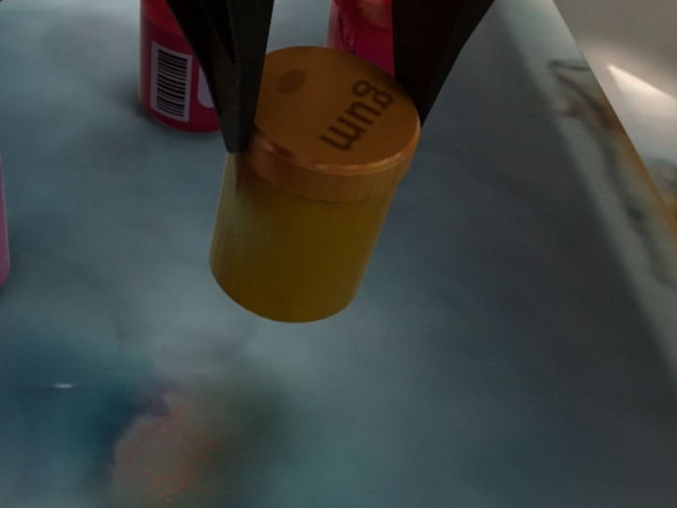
* **the spot at (199, 33) observed depth (cm):** 35
* **distance from camera to the yellow orange container at (248, 253) (cm):** 39
* **the spot at (266, 95)/the spot at (357, 53) closer to camera:** spot at (266, 95)
* **the spot at (241, 196) camera distance (cm):** 37
* **the spot at (266, 95) / the spot at (241, 196) distance (cm):** 4
* **depth at the spot at (393, 124) (cm):** 37
* **distance the spot at (393, 124) to the yellow orange container at (248, 253) (cm):** 7
